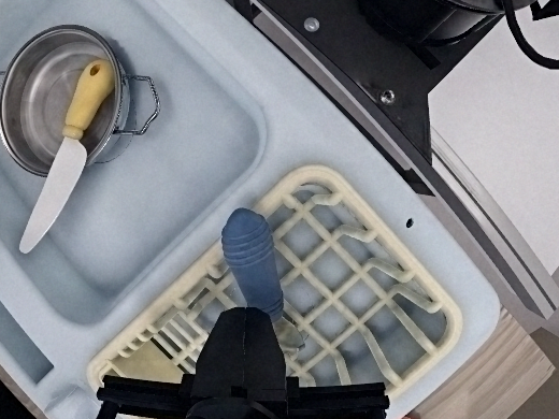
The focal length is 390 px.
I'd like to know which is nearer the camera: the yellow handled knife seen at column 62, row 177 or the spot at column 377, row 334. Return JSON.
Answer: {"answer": "yellow handled knife seen at column 62, row 177"}
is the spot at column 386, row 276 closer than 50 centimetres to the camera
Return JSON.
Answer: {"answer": true}
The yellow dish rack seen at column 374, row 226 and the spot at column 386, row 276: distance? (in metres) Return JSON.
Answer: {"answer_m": 0.075}
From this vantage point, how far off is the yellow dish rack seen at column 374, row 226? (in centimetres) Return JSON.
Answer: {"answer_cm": 18.2}
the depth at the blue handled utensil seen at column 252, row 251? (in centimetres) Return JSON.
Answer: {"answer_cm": 16.5}
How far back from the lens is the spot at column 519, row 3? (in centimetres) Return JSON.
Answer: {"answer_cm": 13.6}
